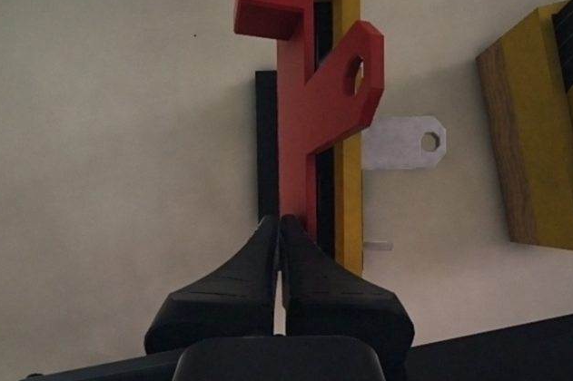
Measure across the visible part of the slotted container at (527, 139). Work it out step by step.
Actual size ≈ 16.8 cm
Edge pixels: (517, 22), (571, 250)
Size in the image = √((571 - 517)² + (250 - 22)²) = 234 px
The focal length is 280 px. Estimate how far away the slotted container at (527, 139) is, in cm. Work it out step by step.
Distance from the camera = focal length · actual size / size in the image = 280 · 16.8 / 234 = 20.1 cm
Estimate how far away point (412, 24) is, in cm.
24.9
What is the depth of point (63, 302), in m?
0.271
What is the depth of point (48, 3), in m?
0.260
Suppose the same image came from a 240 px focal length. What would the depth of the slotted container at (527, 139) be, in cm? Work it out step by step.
Distance from the camera = focal length · actual size / size in the image = 240 · 16.8 / 234 = 17.2 cm
